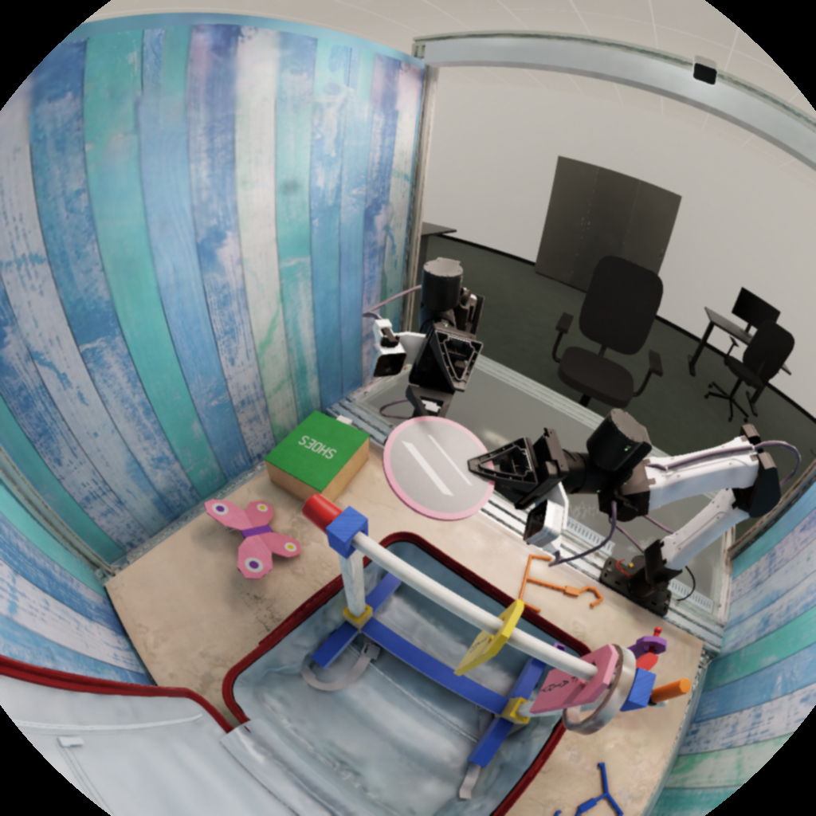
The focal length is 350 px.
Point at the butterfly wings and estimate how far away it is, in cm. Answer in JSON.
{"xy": [256, 534], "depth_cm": 59.9}
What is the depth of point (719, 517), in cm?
38.3
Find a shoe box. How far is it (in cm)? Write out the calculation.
Pixel: (325, 447)
Opposite edges: (290, 434), (350, 482)
Apparent size = √((350 - 290)² + (482 - 434)²) = 77 px
True size ≈ 17.4 cm
Depth = focal length · true size / apparent size = 350 · 17.4 / 77 = 79.1 cm
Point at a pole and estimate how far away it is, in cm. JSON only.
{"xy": [643, 674], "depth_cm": 18.0}
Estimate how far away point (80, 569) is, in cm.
41.7
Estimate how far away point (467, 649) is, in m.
0.498
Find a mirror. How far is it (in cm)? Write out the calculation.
Pixel: (441, 471)
Opposite edges: (396, 427), (479, 509)
Apparent size = √((479 - 396)² + (509 - 427)²) = 117 px
True size ≈ 12.8 cm
Depth = focal length · true size / apparent size = 350 · 12.8 / 117 = 38.3 cm
